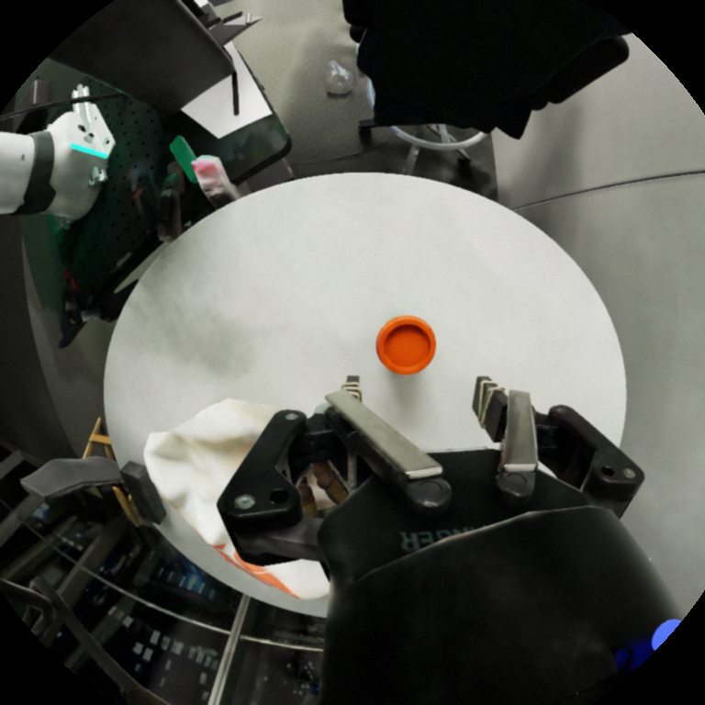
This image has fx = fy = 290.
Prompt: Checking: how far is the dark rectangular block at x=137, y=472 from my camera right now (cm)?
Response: 36.7 cm

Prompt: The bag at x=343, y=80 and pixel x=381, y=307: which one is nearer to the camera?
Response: pixel x=381, y=307

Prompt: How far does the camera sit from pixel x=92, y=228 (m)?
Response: 0.300 m

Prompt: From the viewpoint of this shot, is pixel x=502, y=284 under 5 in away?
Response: no

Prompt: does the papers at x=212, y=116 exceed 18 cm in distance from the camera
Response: yes

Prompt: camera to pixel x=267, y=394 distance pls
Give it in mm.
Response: 324 mm

